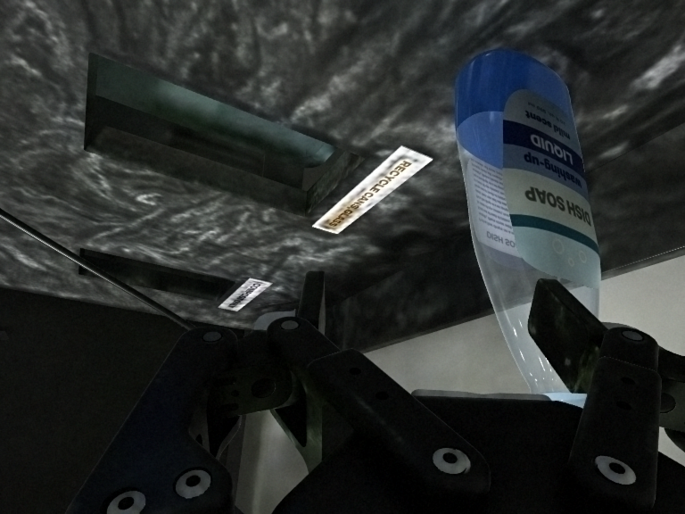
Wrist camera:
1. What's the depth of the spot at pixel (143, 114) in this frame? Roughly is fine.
Its depth is about 75 cm.
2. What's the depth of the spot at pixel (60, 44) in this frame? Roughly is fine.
Its depth is about 32 cm.
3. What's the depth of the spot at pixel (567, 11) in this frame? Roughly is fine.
Its depth is about 28 cm.
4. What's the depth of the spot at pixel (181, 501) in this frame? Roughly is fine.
Its depth is about 7 cm.
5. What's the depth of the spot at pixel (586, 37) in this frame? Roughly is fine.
Its depth is about 30 cm.
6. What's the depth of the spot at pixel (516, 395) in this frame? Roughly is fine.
Its depth is about 10 cm.
